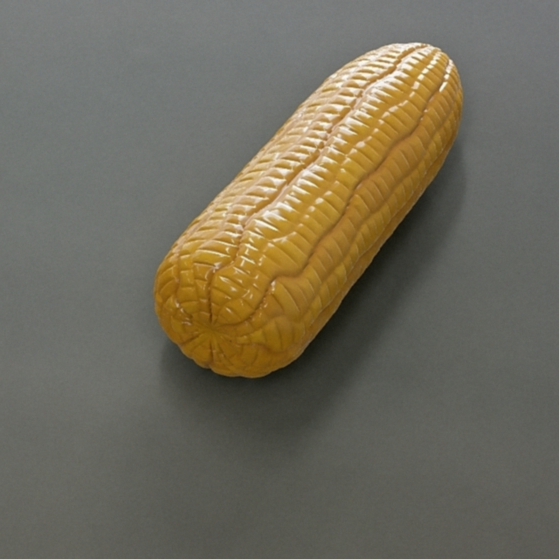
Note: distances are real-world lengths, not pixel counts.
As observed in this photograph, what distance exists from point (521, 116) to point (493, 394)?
116 millimetres

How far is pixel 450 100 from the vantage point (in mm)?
613

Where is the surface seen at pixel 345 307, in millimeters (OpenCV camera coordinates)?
(19, 8, 595)

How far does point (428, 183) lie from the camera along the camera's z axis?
60.6 cm

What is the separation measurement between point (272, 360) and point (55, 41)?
15.5 cm

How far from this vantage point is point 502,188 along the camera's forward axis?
63.7cm

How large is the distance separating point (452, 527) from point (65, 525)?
0.100 meters

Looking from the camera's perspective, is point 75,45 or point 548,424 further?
point 75,45

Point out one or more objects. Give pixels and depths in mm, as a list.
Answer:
- yellow corn (370,160): 581 mm

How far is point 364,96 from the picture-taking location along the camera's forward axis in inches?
23.51

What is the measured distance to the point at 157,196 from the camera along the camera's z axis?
0.614 meters

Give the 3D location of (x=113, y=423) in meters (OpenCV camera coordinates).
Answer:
(-0.044, 0.038, 0.555)

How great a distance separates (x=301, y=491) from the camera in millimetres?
548

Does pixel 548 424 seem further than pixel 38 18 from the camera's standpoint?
No

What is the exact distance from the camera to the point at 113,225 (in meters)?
0.604

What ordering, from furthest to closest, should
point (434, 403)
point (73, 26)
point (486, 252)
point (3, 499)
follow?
1. point (73, 26)
2. point (486, 252)
3. point (434, 403)
4. point (3, 499)

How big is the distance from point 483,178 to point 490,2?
0.278ft

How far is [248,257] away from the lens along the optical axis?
54.5 centimetres
